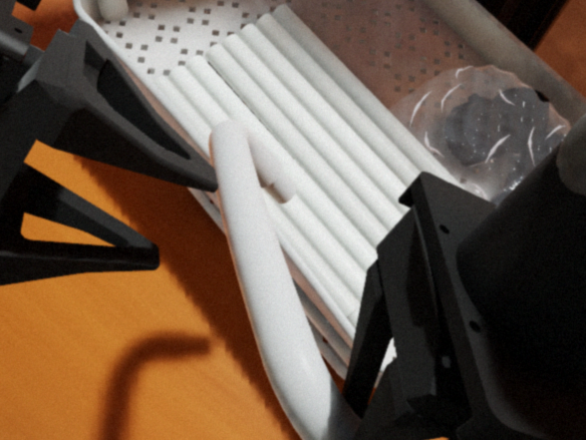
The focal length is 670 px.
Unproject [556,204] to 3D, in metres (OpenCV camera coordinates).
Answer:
(0.069, -0.004, 0.175)

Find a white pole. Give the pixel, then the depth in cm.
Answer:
[295,114], 53.7 cm

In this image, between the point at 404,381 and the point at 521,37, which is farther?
the point at 521,37

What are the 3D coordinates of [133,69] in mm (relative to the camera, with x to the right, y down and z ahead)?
(-123, -116, 515)

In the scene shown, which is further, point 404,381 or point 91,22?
point 91,22

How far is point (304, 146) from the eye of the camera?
52.6 centimetres

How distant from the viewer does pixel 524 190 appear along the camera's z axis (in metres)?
0.190

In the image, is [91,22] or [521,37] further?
[521,37]

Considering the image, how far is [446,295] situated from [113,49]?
0.407 metres

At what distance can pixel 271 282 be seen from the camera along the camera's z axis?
0.269 m

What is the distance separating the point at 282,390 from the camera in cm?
24.4

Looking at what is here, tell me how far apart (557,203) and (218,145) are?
21.1 centimetres

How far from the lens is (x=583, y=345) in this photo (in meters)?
0.179

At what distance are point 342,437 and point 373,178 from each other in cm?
30.8

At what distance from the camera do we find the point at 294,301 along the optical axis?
0.265 metres

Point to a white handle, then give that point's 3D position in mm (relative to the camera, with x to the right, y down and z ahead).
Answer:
(307, 400), at (5, 65, 240)

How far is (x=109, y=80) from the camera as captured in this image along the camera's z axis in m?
0.258

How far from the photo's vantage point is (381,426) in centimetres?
20.5

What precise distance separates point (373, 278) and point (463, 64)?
410 millimetres
